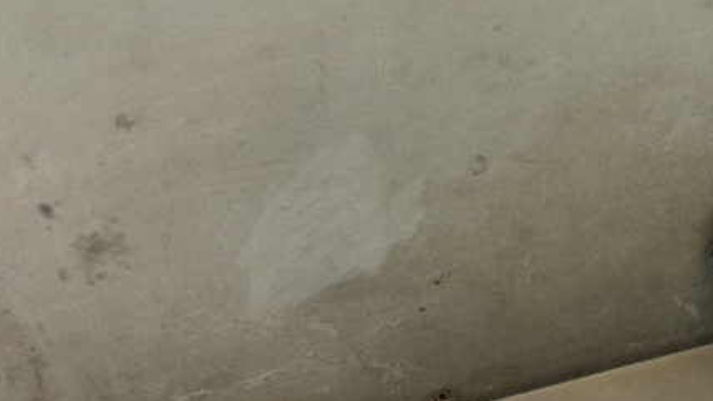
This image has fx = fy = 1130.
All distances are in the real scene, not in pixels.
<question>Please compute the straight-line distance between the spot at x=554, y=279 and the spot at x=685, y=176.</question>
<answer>The Euclidean distance from the spot at x=554, y=279 to the spot at x=685, y=176 measures 12.3 centimetres.</answer>
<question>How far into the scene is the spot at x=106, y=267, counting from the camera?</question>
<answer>Along the camera's viewing axis, the spot at x=106, y=267 is 76.5 centimetres out.</answer>
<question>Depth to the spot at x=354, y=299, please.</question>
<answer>Measured from the camera, the spot at x=354, y=299 is 85.1 centimetres away.</answer>
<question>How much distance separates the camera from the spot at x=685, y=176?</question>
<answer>The distance from the camera to the spot at x=685, y=176 comes out to 85.6 centimetres.</answer>
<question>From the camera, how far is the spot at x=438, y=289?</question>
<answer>From where the picture was taken, the spot at x=438, y=289 is about 86.8 centimetres away.</answer>
